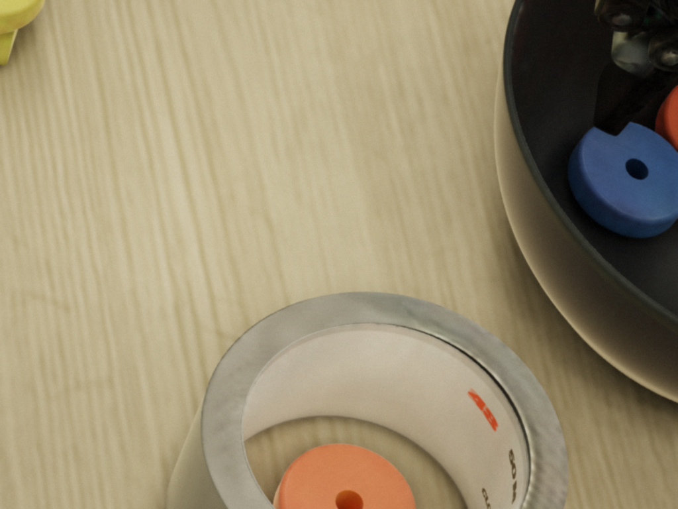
what is distance of pixel (342, 159) to the camera
754 mm.
How far from the camera would you say pixel (328, 4) is?
787 mm.
What's the depth of pixel (567, 504) in this frame?
704 mm.
